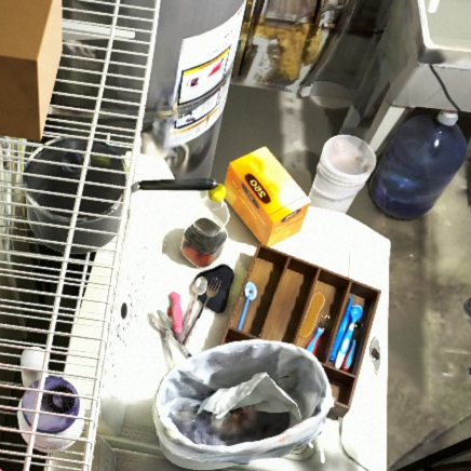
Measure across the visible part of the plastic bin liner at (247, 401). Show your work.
Actual size: about 31.8 cm
Edge pixels: (154, 422), (328, 383)
Size in the image = sqrt((328 - 154)^2 + (422 - 383)^2) = 178 px
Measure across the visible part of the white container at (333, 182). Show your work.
Actual size: about 16.8 cm
Edge pixels: (317, 166), (364, 181)
Size in the image = sqrt((364 - 317)^2 + (181 - 166)^2) = 49 px
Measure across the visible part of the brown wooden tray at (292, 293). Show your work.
Actual size: about 29.6 cm
Edge pixels: (234, 304), (363, 354)
Size in the image = sqrt((363 - 234)^2 + (354 - 304)^2) = 138 px
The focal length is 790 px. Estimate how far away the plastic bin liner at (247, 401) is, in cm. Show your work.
Distance = focal length * actual size / size in the image = 790 * 31.8 / 178 = 141.1 cm
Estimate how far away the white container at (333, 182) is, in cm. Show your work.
Distance = focal length * actual size / size in the image = 790 * 16.8 / 49 = 270.9 cm
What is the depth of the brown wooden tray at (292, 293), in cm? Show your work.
Distance = focal length * actual size / size in the image = 790 * 29.6 / 138 = 169.4 cm
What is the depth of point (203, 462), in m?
1.464
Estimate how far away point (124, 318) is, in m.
1.644
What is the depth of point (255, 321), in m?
1.741
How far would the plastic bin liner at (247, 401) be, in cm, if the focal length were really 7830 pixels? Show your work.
Distance = focal length * actual size / size in the image = 7830 * 31.8 / 178 = 1398.8 cm
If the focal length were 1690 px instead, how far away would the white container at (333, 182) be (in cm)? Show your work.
Distance = focal length * actual size / size in the image = 1690 * 16.8 / 49 = 579.4 cm
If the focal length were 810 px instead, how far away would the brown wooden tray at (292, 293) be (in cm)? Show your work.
Distance = focal length * actual size / size in the image = 810 * 29.6 / 138 = 173.7 cm
